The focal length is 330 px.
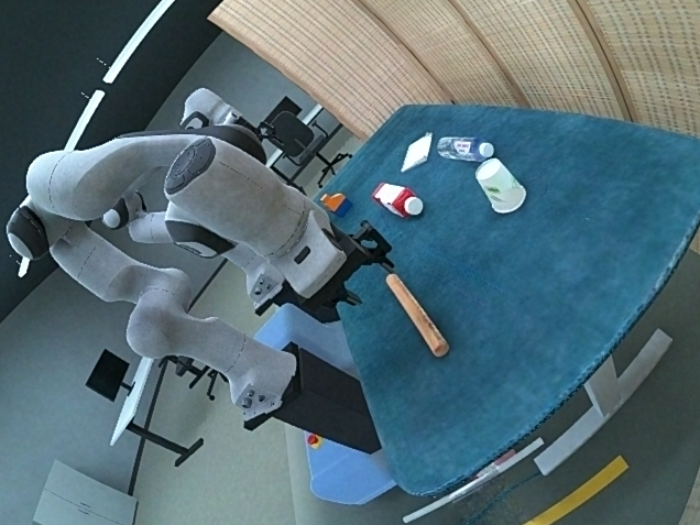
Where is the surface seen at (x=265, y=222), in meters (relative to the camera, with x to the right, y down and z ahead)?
(-0.084, -0.040, 0.324)

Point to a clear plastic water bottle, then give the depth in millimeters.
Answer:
[472, 144], 688 millimeters

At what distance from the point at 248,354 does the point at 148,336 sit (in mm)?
236

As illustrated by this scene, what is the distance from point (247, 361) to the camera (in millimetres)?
690

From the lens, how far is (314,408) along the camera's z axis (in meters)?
0.764

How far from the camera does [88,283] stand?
52.0 cm

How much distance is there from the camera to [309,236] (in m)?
0.350

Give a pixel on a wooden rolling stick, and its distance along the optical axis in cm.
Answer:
[420,315], 55.8 cm

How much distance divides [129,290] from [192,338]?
0.175 meters

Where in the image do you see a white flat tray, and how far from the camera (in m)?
(417,150), 1.007 m

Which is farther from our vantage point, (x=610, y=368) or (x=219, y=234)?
(x=610, y=368)

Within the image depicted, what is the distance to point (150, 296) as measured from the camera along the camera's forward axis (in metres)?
0.588

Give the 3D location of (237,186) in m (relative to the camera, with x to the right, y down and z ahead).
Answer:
(-0.103, -0.071, 0.289)

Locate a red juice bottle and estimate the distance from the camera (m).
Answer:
[387, 197], 0.838 m

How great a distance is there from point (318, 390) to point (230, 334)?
0.820ft

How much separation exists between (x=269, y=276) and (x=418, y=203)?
0.600 metres

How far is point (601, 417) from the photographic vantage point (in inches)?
28.75

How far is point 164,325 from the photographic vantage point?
1.821 ft

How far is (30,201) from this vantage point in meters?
0.369

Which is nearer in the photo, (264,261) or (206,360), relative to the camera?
(206,360)

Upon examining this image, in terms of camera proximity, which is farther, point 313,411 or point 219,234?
point 313,411
